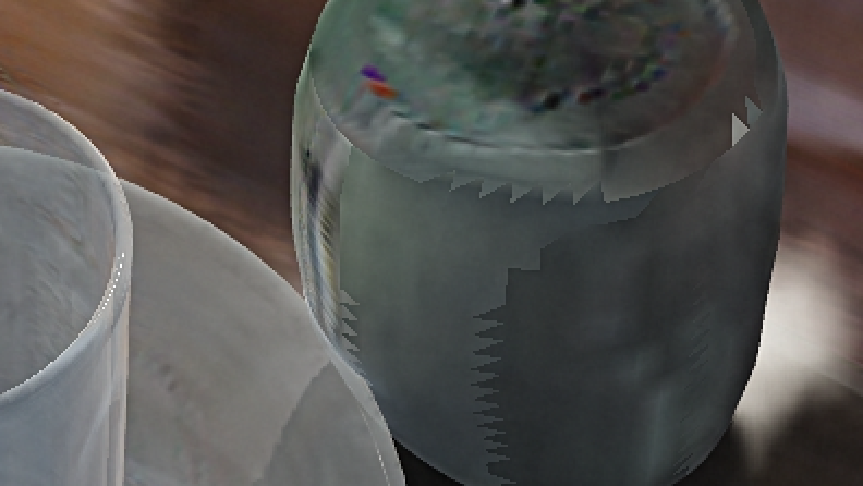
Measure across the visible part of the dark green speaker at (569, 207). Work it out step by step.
Actual span ≈ 9.5 cm
Endpoints: (292, 196), (781, 216)
Span in pixels = sqrt((781 - 292)^2 + (216 - 196)^2) = 489 px
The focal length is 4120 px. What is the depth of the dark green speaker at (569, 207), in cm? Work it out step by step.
Depth = focal length * actual span / span in pixels = 4120 * 9.5 / 489 = 80.0 cm
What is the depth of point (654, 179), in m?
0.766
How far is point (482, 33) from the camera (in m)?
0.786
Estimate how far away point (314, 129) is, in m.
0.782
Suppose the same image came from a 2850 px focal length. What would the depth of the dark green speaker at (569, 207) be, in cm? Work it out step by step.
Depth = focal length * actual span / span in pixels = 2850 * 9.5 / 489 = 55.4 cm
